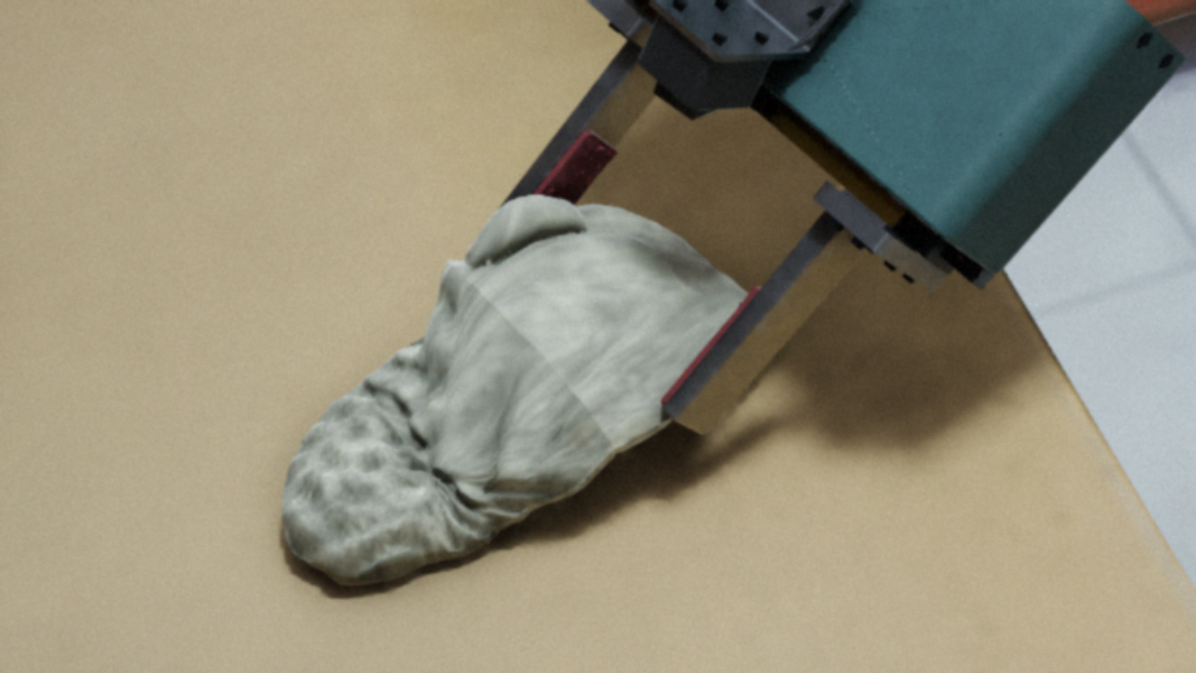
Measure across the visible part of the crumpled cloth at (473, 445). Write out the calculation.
Physical span ≈ 13.0 cm
Opposite edges: (360, 585), (655, 222)
Apparent span = √((655 − 360)² + (585 − 222)²) = 468 px
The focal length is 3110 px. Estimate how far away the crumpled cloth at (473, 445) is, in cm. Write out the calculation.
Depth = focal length × physical span / apparent span = 3110 × 13.0 / 468 = 86.4 cm
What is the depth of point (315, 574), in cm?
83.3
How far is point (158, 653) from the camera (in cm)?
82.1
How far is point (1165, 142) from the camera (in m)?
2.009
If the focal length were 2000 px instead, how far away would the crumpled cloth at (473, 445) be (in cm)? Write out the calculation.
Depth = focal length × physical span / apparent span = 2000 × 13.0 / 468 = 55.6 cm
